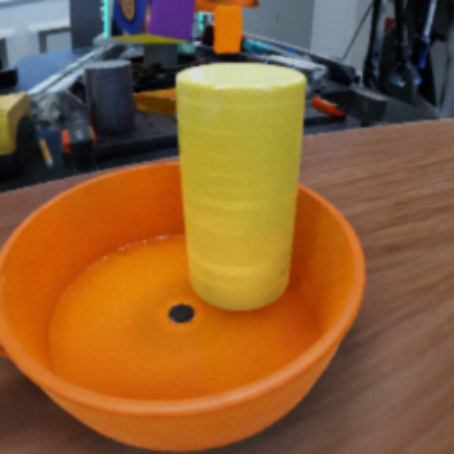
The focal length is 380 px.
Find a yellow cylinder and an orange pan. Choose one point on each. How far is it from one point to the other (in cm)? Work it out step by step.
Yellow cylinder: at (235, 165), depth ≈ 7.8 cm
Orange pan: at (60, 318), depth ≈ 9.4 cm
Offset across the image ≈ 6.5 cm
Depth offset = 9.4 − 7.8 = 1.6 cm
Total distance = √(offset across the image² + depth offset²) = √(6.5² + 1.6²) = 6.7 cm
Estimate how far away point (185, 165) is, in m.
0.085
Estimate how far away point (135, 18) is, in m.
0.369
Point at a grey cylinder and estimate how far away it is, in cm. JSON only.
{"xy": [113, 101], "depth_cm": 29.9}
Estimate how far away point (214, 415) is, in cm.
5.3
